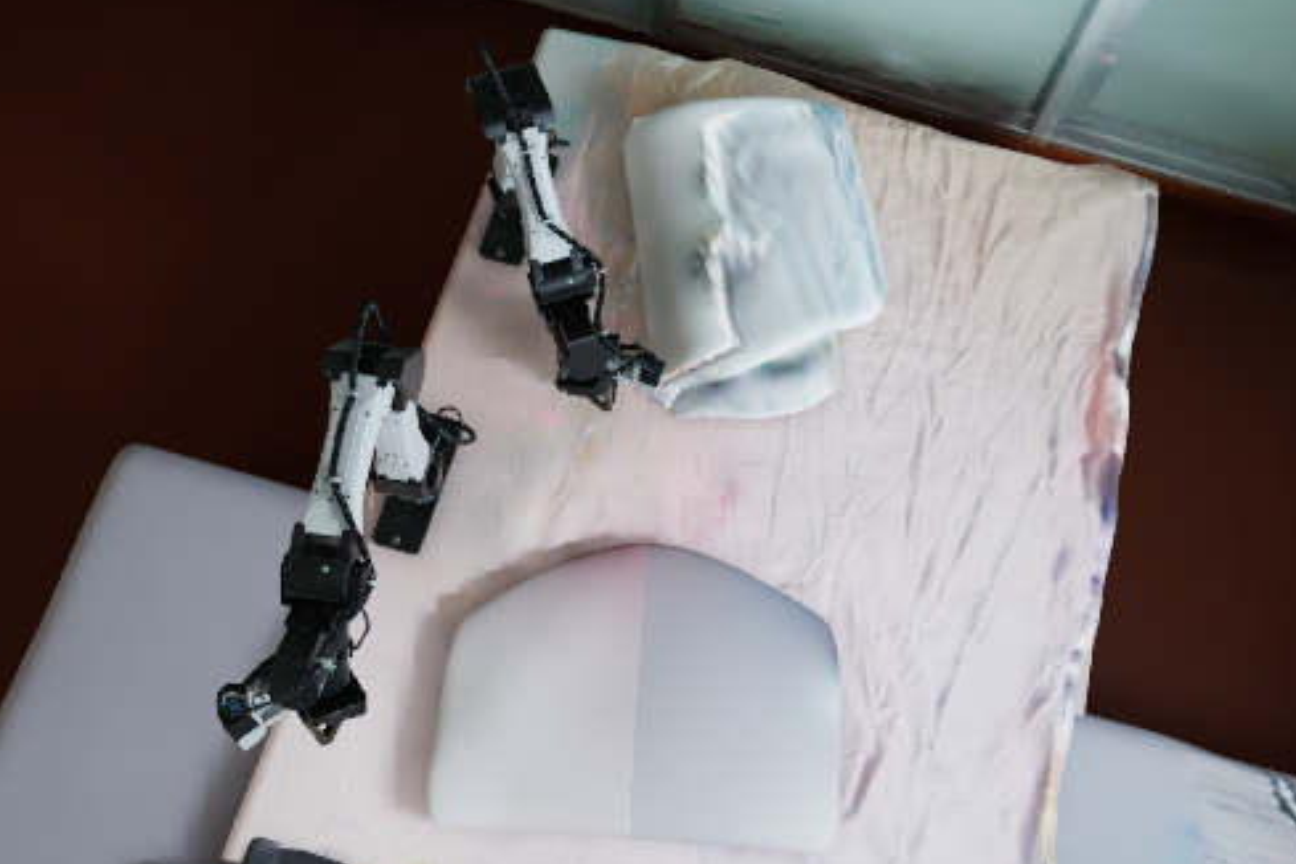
The width of the pale folded quilt located at x=761, y=205 is about 0.36 meters.
Edge to edge, the pillow located at x=748, y=685 spans about 0.52 meters.
